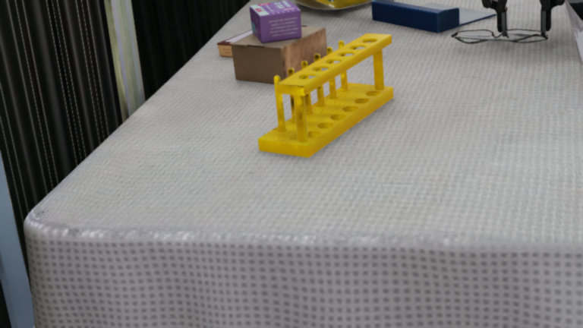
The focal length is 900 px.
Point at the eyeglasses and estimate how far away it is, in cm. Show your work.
Position in the image: (512, 32)
Edges: (451, 37), (548, 35)
Span in pixels = √((548 − 451)² + (37 − 35)²) = 97 px
Physical span ≈ 13.4 cm
Distance from the camera = focal length × physical span ÷ span in pixels = 900 × 13.4 ÷ 97 = 124.3 cm
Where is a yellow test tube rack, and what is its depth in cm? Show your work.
Position in the image: (294, 133)
Edges: (310, 64), (346, 130)
Span in pixels = √((346 − 310)² + (130 − 64)²) = 75 px
Physical span ≈ 9.0 cm
Distance from the camera = focal length × physical span ÷ span in pixels = 900 × 9.0 ÷ 75 = 108.0 cm
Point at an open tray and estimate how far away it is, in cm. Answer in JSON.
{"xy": [431, 23], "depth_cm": 143.3}
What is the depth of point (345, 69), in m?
1.037
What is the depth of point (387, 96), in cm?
114.4
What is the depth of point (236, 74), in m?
1.293
